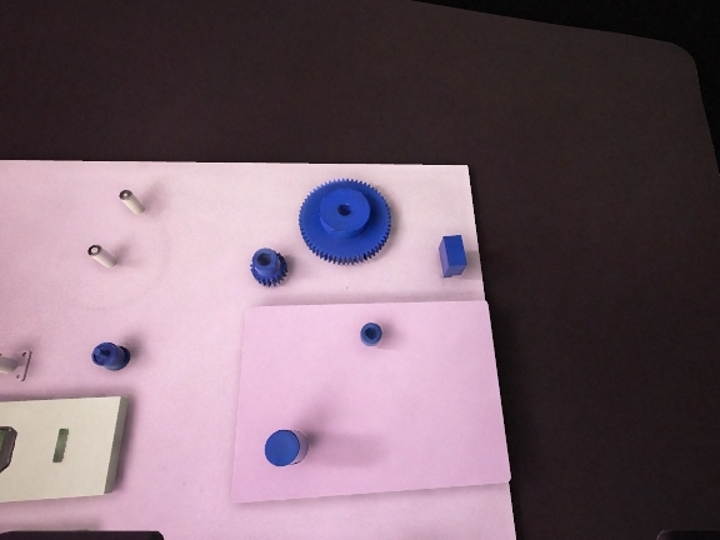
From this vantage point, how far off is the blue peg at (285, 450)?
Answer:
Around 20.7 centimeters.
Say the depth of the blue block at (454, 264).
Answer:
Around 26.7 centimeters.
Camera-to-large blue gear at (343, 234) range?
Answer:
Around 28.4 centimeters.
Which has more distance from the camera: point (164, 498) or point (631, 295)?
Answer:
Point (631, 295).
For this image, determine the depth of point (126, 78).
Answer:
Around 36.0 centimeters.
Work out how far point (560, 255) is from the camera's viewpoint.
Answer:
Around 30.5 centimeters.
